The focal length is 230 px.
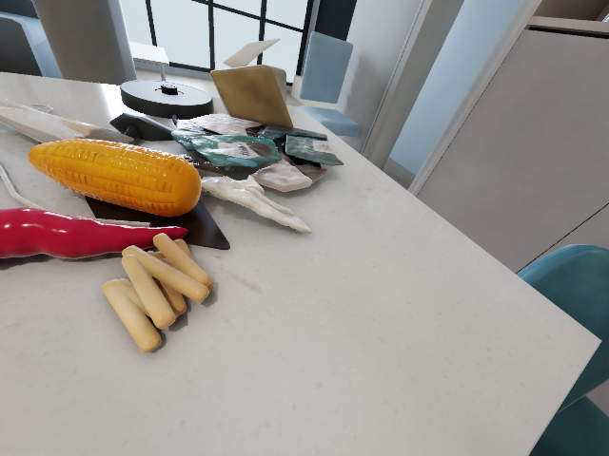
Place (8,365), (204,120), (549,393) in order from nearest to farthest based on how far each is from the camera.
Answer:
(8,365) → (549,393) → (204,120)

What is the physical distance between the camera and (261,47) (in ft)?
1.054

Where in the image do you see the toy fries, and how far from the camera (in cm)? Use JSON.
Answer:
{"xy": [162, 275], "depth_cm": 12.9}

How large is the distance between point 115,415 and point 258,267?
0.099 m

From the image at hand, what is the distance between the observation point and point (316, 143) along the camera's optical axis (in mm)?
311

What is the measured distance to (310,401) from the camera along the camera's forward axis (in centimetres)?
11.4

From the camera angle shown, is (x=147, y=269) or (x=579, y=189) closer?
(x=147, y=269)

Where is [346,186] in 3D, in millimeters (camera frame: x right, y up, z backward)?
(55, 54, -295)

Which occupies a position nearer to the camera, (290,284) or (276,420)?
(276,420)

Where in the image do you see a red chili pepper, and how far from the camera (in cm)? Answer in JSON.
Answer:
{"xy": [50, 235], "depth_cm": 12.6}

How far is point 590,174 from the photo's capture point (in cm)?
61.2

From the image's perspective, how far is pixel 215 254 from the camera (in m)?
0.168

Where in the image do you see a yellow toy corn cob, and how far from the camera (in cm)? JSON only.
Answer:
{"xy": [96, 179], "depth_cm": 15.3}

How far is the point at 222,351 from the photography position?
0.121m

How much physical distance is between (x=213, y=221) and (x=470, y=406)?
0.686ft

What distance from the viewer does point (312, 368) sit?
0.125 metres

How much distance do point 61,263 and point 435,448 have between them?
0.752 ft

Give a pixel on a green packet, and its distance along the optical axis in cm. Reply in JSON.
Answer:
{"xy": [232, 155], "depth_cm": 24.2}

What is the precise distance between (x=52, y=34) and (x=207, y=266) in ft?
5.705

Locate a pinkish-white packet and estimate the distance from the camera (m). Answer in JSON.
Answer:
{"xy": [224, 123], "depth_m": 0.311}

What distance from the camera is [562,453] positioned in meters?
0.449

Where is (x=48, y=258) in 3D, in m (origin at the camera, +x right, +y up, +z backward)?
(-0.156, -0.019, -0.138)
